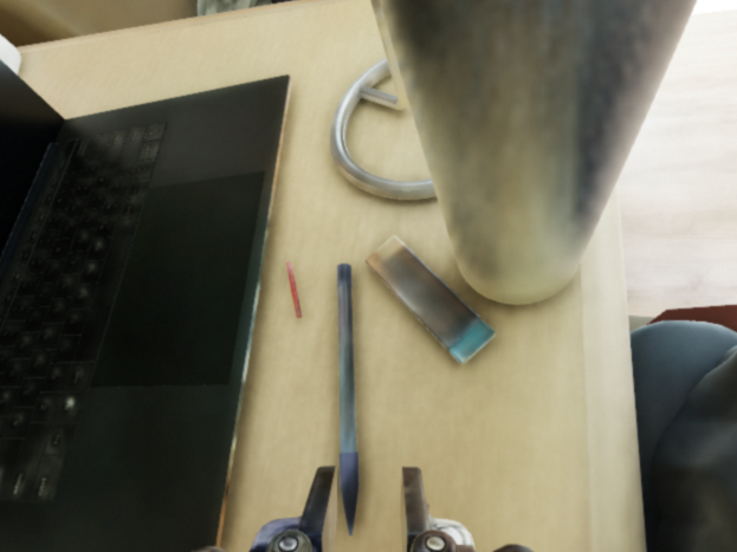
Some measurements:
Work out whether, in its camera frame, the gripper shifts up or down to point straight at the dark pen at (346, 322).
Up.
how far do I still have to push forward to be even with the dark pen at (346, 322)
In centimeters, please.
9.9 cm.
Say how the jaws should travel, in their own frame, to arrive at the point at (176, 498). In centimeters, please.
10.6 cm to the left; 4.7 cm down; 6.8 cm forward.
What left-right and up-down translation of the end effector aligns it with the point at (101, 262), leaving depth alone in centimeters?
20.2 cm to the left; 7.3 cm up.
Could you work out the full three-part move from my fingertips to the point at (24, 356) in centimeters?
24.3 cm to the left; 1.0 cm up; 13.8 cm forward.
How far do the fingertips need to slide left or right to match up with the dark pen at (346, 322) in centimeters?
1.8 cm to the left.
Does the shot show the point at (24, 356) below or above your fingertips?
Above.
